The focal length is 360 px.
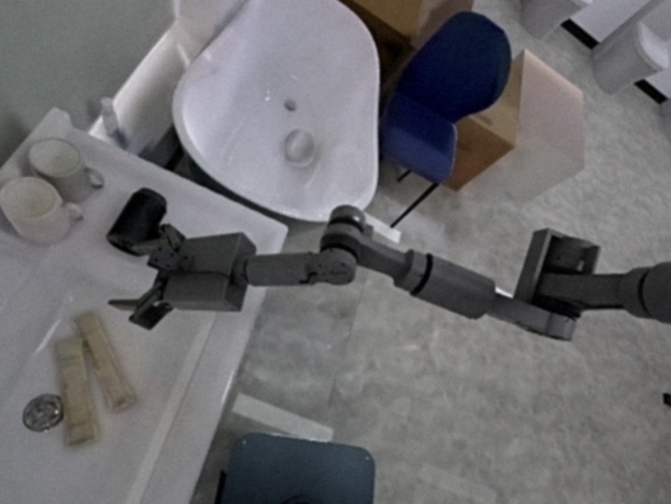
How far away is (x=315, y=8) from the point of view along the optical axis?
1.74 metres

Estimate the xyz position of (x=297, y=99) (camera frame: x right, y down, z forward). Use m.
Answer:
(-0.212, -0.783, 1.944)

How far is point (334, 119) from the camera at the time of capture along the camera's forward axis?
1884 millimetres

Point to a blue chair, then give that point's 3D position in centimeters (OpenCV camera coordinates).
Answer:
[475,50], at (57.3, -83.3, 162.4)

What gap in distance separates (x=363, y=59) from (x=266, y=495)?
71.53 inches

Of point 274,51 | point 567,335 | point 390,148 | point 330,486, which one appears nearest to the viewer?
point 567,335

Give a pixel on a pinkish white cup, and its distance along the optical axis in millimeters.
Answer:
(32, 223), 564 millimeters

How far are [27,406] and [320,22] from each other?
184.5 cm

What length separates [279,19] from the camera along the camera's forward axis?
168.3cm

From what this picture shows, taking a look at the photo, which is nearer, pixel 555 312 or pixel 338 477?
pixel 555 312

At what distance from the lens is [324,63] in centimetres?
187.9

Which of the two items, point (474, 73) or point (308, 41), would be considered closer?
point (474, 73)

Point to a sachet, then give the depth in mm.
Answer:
(105, 368), 686 mm

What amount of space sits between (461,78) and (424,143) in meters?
0.31

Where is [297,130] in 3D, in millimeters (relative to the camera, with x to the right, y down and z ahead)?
(-196, -578, 1784)

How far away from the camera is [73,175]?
61.5 centimetres

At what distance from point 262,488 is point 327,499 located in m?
0.23

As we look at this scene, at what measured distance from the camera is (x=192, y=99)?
1159mm

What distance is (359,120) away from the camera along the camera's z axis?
160.0cm

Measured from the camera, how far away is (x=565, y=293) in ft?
1.44
